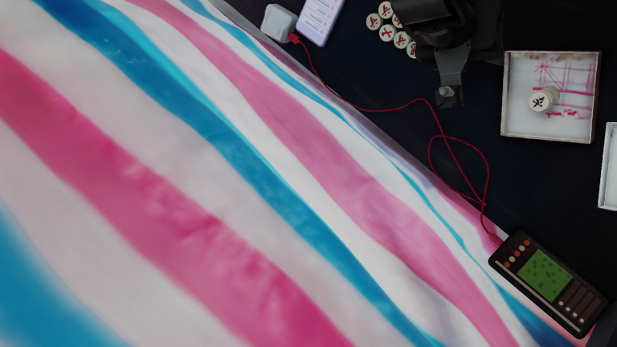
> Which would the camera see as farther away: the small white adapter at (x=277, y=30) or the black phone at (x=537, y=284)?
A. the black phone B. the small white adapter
B.
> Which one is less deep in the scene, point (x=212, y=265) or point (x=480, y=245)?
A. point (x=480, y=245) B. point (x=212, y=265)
B.
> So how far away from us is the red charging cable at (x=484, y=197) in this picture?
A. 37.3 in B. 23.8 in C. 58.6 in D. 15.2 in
A.
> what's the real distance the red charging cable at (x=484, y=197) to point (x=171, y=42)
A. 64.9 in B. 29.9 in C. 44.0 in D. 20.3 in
D.
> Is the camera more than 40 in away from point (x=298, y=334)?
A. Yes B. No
B.
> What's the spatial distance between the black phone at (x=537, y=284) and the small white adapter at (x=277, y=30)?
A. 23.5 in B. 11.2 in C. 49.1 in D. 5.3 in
A.
